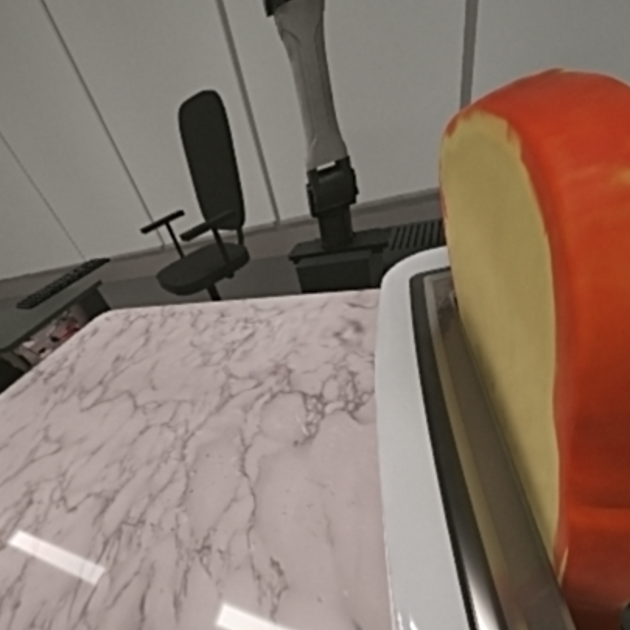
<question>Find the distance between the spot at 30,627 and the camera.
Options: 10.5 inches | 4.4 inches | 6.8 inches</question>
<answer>6.8 inches</answer>
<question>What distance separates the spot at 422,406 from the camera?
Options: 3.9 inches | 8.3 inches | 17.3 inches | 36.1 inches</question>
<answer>3.9 inches</answer>
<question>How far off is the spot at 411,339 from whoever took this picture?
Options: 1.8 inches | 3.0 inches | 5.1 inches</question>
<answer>5.1 inches</answer>
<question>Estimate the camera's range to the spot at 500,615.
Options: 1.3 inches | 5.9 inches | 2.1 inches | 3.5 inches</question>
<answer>2.1 inches</answer>
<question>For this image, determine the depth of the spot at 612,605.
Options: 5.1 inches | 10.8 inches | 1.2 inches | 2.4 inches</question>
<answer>2.4 inches</answer>
